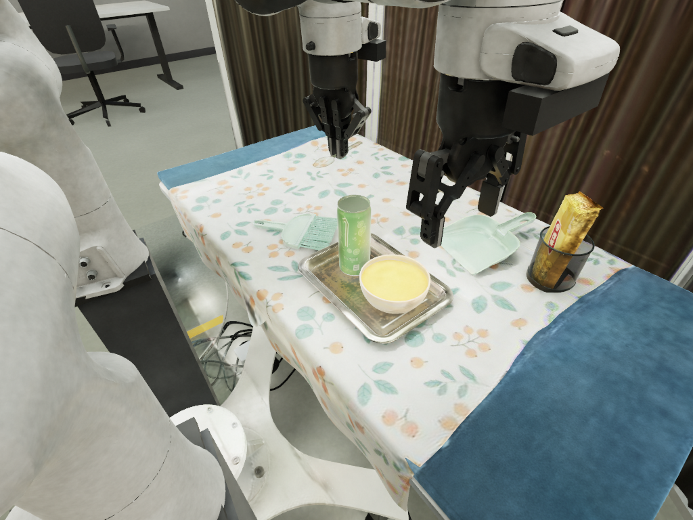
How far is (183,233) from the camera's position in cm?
206.1

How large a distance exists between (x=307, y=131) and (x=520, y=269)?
32.88 inches

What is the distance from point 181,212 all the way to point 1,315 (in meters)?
0.807

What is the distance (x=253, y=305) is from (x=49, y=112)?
41.6cm

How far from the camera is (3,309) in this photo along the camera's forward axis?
0.166 metres

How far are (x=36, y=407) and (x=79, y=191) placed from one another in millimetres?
564

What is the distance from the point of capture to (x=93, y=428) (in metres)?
0.232

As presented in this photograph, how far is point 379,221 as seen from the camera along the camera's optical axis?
856 millimetres

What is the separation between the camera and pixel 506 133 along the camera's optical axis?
12.59 inches

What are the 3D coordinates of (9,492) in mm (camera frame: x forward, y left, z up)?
(152, 135, -93)

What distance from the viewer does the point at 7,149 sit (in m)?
0.511

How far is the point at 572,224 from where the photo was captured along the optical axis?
23.06 inches

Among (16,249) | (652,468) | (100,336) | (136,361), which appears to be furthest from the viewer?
(136,361)

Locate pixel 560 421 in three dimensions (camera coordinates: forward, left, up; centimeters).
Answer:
(49.8, -27.9, -21.1)

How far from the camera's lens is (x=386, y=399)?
1.726ft

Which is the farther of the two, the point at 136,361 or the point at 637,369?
the point at 136,361

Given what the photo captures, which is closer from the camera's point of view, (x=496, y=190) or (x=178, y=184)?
(x=496, y=190)
